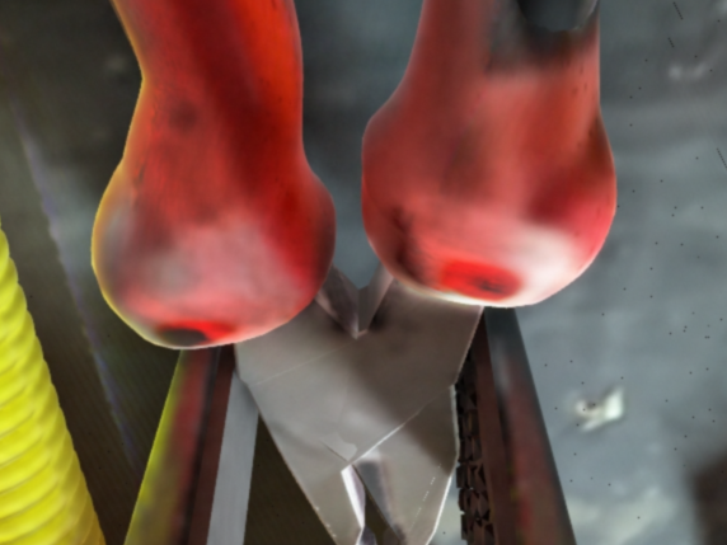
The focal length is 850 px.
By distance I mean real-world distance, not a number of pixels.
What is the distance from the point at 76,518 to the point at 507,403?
79 millimetres

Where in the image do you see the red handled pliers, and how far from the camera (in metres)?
[478,182], 0.078 metres

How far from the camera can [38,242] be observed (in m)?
0.136

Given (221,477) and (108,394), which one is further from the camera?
(108,394)

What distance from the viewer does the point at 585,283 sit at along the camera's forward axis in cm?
14.0

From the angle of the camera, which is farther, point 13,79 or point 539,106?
point 13,79

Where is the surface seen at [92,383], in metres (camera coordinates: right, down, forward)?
(-0.049, 0.020, 0.152)

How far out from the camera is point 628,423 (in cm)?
15.6

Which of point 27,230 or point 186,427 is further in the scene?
point 27,230

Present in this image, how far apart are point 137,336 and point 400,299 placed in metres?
0.065

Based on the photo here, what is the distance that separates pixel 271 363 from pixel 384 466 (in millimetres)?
26

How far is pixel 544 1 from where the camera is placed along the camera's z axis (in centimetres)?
7.0

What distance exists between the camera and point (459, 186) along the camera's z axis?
79 millimetres

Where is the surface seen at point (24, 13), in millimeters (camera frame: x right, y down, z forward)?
(-46, -35, 116)

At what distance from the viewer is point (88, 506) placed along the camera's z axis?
146mm

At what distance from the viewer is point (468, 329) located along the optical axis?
101 millimetres

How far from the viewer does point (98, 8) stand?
0.116 metres

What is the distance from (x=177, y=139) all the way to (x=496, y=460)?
5.0 cm
